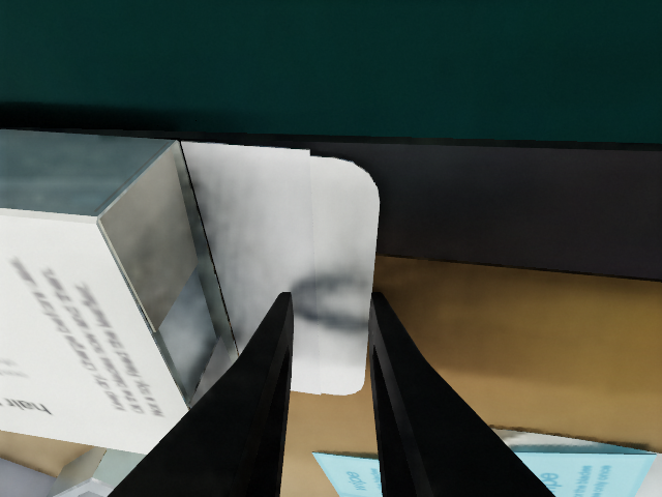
Measure the gap from the fingertips to pixel (213,321). Tell me briefly.
About 1.7 in from pixel (213,321).
Is the gripper lined up with pixel (71,84) to within 1 in?
no
Measured only along the gripper's pointing direction, how far away from the fingertips is pixel (71,84)? Tell me briefly.
Approx. 0.5 in.
What is the remaining forward travel for the fingers to reach pixel (58,469)? Tell me briefly.
Still 1.2 in.
What lateral offset separates pixel (58,469) from the gripper's fingertips? Tell me briefly.
Approximately 7.9 in to the left.
